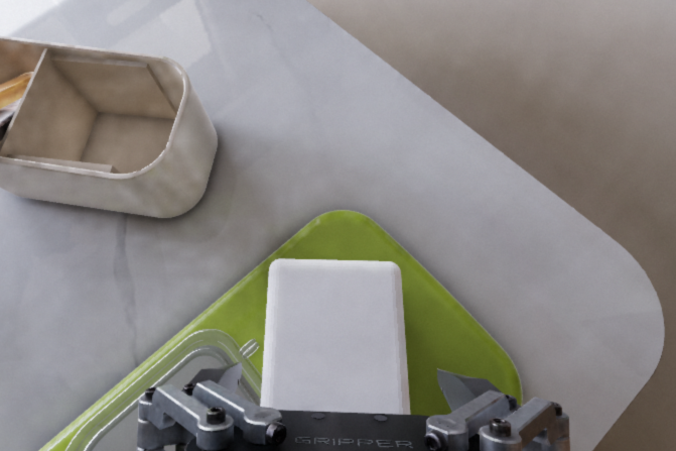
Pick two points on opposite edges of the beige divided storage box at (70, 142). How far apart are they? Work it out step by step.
Physical size ≈ 15.0 cm
Opposite edges: (62, 202), (85, 46)
Size in the image = sqrt((85 - 62)^2 + (202 - 46)^2) = 158 px
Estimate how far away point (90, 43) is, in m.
0.485
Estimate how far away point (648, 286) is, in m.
0.343
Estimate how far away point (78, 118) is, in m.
0.410
